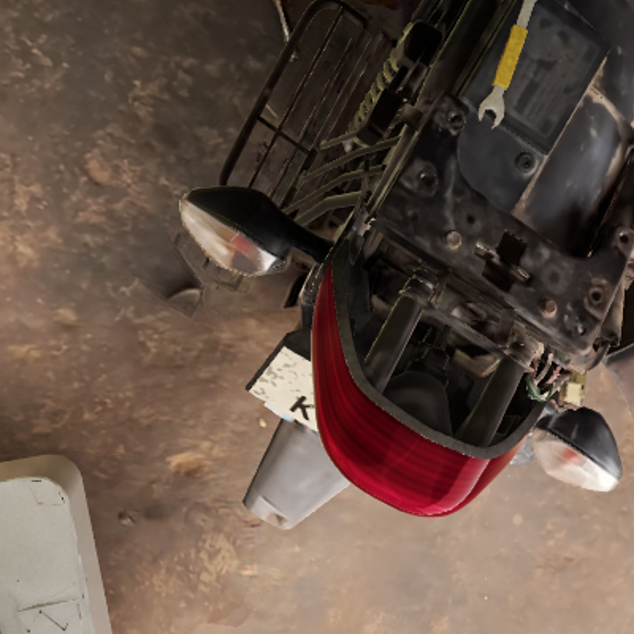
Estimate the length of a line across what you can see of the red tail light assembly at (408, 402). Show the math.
Physical size ≈ 17.3 cm
Edge pixels: (312, 324), (497, 474)
Apparent size = √((497 - 312)² + (474 - 324)²) = 238 px
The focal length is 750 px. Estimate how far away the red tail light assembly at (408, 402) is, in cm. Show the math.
Distance = focal length × physical size / apparent size = 750 × 17.3 / 238 = 54.5 cm
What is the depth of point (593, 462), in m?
0.667
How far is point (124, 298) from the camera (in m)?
1.286
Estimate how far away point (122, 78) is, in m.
1.247
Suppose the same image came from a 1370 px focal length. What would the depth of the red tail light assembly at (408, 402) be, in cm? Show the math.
Distance = focal length × physical size / apparent size = 1370 × 17.3 / 238 = 99.6 cm
